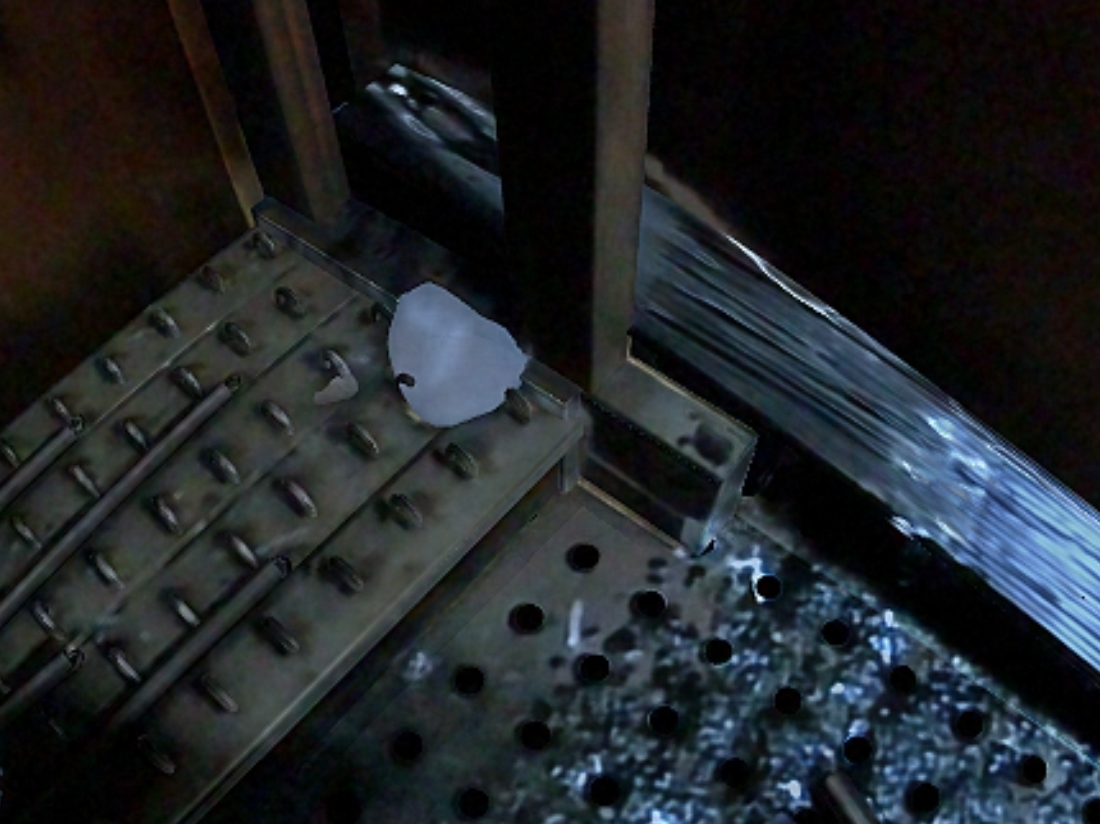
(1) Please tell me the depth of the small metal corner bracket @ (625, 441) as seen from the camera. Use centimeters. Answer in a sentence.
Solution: Seen from the camera, the small metal corner bracket @ (625, 441) lies at a depth of 47.5 cm.
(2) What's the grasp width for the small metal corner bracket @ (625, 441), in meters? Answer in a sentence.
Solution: To fit around the small metal corner bracket @ (625, 441), the fingers should spread 0.112 m.
